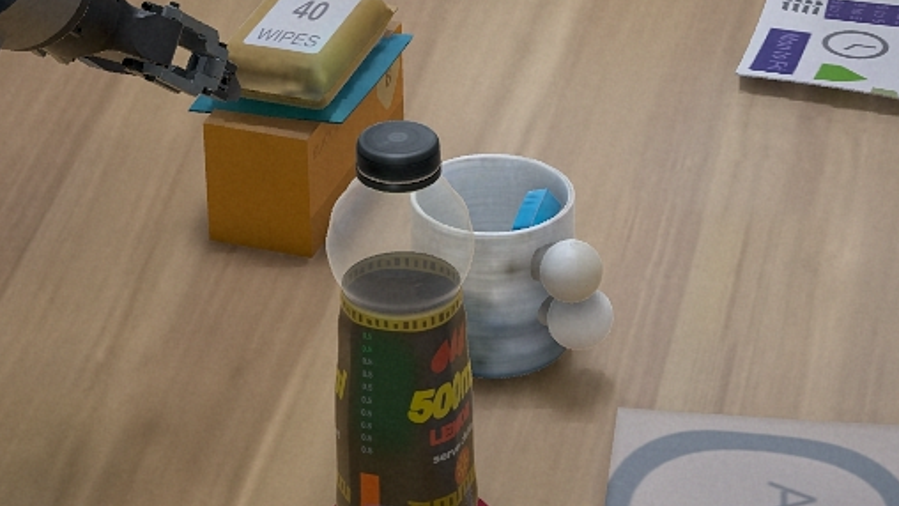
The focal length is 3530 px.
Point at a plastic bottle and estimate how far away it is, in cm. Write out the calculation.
Location: (429, 475)
Opposite edges: (338, 359), (468, 357)
Size in the image = sqrt((468 - 338)^2 + (359 - 357)^2) = 130 px
Actual size ≈ 6.5 cm
Depth = focal length * actual size / size in the image = 3530 * 6.5 / 130 = 176.5 cm
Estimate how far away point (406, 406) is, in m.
1.74
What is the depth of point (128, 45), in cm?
178.0
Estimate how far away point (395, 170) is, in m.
1.68
